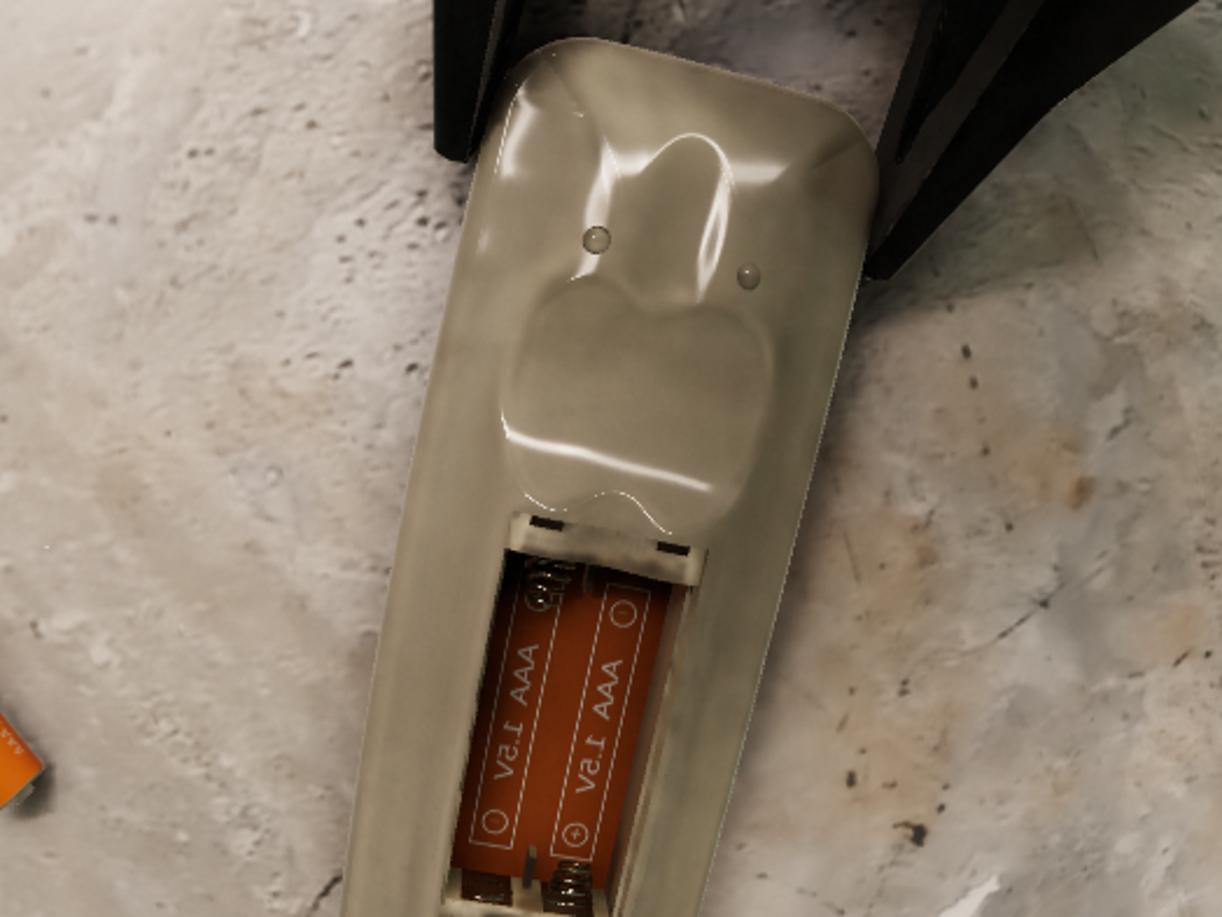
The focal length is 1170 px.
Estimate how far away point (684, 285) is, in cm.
12.9
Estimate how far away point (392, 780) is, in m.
0.142
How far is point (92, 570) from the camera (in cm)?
14.4
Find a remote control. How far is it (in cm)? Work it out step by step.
Position in the image: (642, 624)
Edges: (401, 511), (779, 601)
Span in the image = √((779 - 401)² + (601 - 511)²) = 389 px
Actual span ≈ 4.7 cm
Depth = focal length × actual span / span in the image = 1170 × 4.7 / 389 = 14.1 cm
